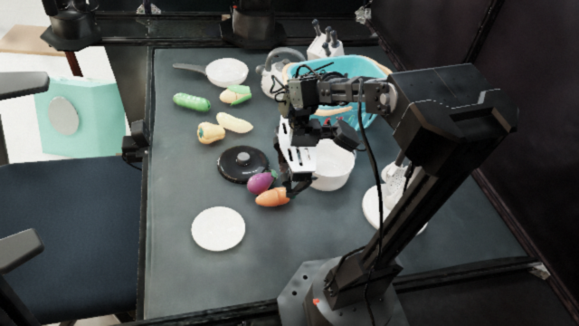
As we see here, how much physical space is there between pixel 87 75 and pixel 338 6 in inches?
62.75

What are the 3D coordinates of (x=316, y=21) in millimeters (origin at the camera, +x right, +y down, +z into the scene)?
(67, -358, 1011)

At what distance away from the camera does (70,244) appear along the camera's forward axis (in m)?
1.019

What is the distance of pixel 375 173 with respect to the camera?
1.198 ft

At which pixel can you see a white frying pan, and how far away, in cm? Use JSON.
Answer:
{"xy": [227, 70], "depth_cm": 113.3}

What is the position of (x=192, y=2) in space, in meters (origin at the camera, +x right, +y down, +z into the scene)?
(-0.321, -0.530, 1.320)

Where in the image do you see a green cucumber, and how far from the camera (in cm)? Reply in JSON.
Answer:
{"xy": [204, 107], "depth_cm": 98.1}

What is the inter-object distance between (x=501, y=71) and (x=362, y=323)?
0.626m

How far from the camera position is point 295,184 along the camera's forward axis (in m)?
0.866

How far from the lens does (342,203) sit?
0.843m

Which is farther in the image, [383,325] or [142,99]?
[142,99]

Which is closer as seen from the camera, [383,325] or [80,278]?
[383,325]

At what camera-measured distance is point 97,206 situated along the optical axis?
1108 mm

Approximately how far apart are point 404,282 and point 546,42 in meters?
0.517

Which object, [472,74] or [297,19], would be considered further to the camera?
[297,19]

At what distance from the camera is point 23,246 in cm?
76.3

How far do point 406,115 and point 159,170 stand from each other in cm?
65.0

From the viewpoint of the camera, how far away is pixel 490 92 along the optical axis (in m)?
0.338

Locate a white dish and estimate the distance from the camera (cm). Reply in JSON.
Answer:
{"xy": [204, 230], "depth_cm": 75.2}

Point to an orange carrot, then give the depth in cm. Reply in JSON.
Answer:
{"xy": [275, 195], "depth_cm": 79.6}

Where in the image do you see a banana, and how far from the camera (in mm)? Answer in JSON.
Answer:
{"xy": [240, 125], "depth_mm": 938}

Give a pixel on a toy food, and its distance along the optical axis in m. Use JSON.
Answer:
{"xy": [205, 132], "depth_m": 0.887}

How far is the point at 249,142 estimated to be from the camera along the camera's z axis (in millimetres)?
943
